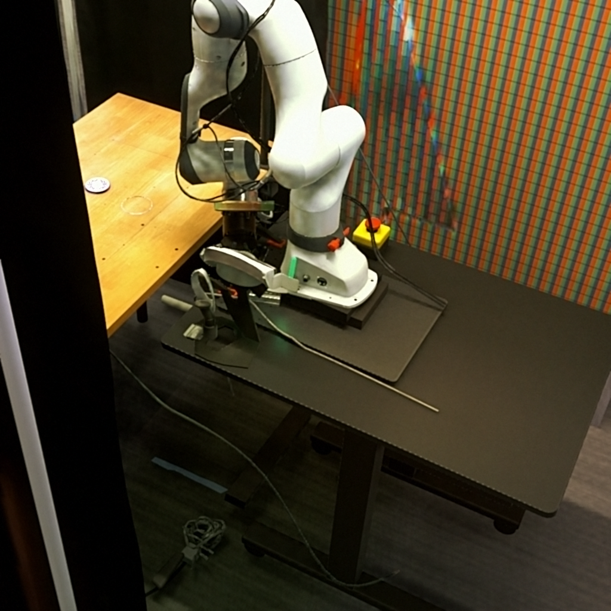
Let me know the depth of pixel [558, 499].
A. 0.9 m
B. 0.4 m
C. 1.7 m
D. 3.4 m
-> C
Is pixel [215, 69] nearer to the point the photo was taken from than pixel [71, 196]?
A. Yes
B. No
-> B
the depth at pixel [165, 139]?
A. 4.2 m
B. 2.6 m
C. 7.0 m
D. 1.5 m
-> B
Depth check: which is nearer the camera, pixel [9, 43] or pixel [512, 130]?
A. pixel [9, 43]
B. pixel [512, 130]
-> A
